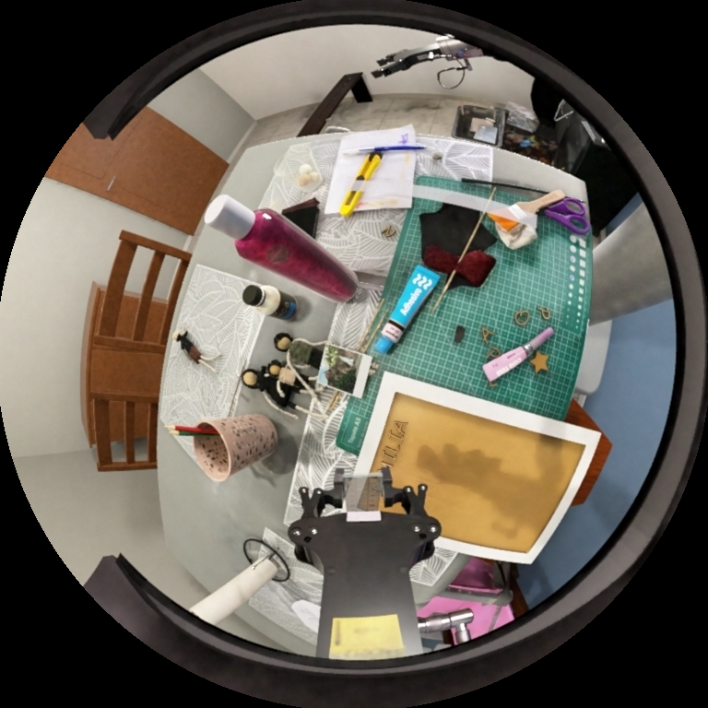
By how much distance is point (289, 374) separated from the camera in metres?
0.37

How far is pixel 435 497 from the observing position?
29.2cm

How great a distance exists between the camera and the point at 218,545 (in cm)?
46.3

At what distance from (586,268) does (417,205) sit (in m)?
0.28

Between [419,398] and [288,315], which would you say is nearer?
[419,398]

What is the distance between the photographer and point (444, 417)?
0.974ft

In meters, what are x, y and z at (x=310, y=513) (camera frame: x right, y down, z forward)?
(-0.028, 0.103, 0.133)

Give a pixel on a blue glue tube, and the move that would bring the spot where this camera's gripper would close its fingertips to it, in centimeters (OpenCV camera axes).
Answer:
(419, 289), offset (8.0, -18.5, 12.6)

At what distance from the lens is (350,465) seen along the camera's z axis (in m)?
0.34

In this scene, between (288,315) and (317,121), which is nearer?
(288,315)

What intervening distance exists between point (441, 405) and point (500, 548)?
0.857 feet

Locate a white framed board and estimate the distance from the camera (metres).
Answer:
(475, 465), 0.277 metres

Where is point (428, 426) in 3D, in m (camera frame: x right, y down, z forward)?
(0.097, 0.095, 0.303)

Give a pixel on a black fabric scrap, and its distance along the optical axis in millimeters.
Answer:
(449, 229), 303 millimeters

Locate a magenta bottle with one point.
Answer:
(313,261)

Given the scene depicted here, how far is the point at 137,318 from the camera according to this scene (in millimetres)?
615

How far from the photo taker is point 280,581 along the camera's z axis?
1.221ft

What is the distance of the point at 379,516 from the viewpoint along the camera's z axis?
0.13 meters

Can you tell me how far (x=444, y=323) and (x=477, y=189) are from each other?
0.23 m

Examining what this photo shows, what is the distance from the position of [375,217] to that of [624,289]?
0.49 m

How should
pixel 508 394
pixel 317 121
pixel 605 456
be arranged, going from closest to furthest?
pixel 508 394, pixel 605 456, pixel 317 121
